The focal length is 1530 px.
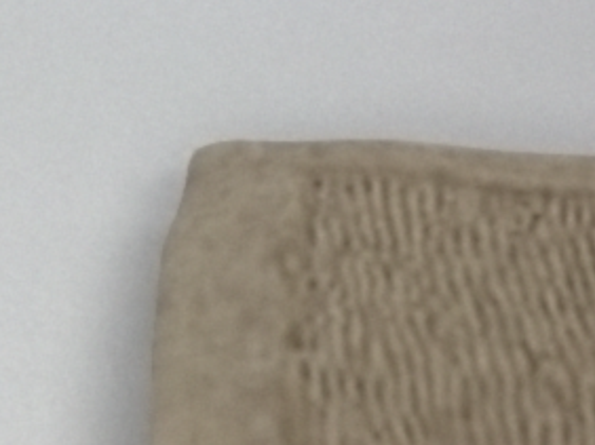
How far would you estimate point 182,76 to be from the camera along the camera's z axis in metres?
0.235

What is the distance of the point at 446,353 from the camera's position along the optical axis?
0.583ft

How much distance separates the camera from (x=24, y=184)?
0.216 m

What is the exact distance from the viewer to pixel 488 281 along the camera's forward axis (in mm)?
186

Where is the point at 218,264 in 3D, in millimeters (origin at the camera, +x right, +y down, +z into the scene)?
(-10, 5, 185)

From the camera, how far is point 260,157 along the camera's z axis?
0.668ft

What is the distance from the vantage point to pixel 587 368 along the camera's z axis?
7.01 inches

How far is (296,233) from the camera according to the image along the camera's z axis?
189 mm

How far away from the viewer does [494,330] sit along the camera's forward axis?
180 millimetres

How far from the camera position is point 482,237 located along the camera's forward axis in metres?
0.191
